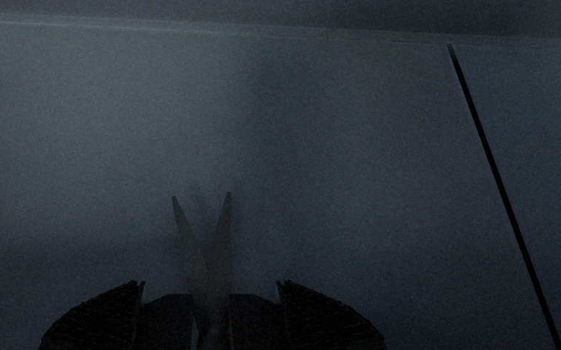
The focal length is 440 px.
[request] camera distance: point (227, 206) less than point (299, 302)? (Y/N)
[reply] N
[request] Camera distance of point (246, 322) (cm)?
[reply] 14 cm
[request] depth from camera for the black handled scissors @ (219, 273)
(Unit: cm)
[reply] 17 cm
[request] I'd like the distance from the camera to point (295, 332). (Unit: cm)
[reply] 13 cm
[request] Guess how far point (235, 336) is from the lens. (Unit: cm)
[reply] 13 cm
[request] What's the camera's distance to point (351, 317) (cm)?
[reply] 14 cm
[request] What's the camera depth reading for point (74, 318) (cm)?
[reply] 13 cm
